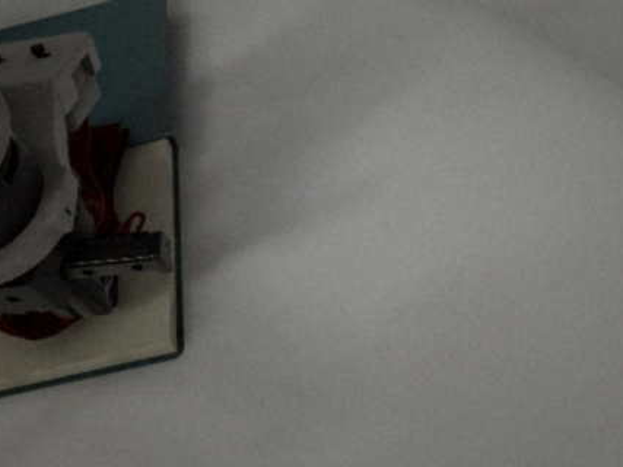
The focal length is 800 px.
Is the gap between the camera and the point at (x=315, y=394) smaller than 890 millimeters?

yep

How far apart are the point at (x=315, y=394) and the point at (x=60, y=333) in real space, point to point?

roughly 136 millimeters

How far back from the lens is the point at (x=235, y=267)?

roughly 422 millimeters

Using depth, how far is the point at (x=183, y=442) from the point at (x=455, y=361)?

roughly 130 millimeters

